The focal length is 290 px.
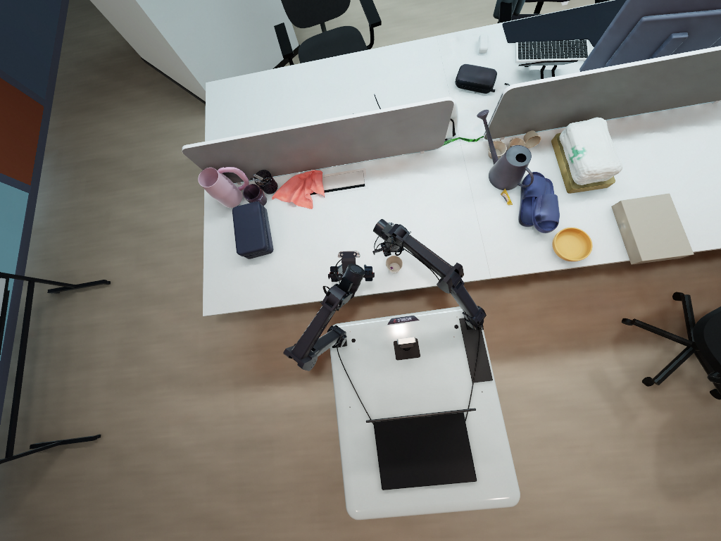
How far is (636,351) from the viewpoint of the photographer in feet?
6.111

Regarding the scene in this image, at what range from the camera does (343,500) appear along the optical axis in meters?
1.864

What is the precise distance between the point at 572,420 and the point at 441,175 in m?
1.711

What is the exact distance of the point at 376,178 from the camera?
151.9 cm

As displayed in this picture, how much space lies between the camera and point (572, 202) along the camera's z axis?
4.511ft

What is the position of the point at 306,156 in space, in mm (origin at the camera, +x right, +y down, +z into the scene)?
(-263, -558, 1428)

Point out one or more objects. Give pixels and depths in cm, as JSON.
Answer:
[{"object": "black case", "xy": [465, 77], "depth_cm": 152.8}, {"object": "pink jug", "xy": [216, 187], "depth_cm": 139.1}, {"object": "dark watering can", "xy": [507, 169], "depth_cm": 130.5}, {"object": "carton", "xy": [657, 220], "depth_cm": 125.4}, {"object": "orange cloth", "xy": [299, 189], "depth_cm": 152.6}]

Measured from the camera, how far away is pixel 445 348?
1296 millimetres

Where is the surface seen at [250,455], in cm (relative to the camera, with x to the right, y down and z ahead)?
(-74.8, 125.4, 198.8)

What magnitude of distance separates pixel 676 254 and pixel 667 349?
3.437 ft

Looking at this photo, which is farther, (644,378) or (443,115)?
(644,378)

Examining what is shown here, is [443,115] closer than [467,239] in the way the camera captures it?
Yes

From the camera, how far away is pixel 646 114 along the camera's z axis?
1430 mm

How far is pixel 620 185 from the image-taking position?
1367 millimetres

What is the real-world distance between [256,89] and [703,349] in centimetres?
273.7

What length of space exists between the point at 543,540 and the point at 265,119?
2920 mm

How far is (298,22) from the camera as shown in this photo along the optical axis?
78.47 inches

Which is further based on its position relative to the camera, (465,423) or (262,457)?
(262,457)
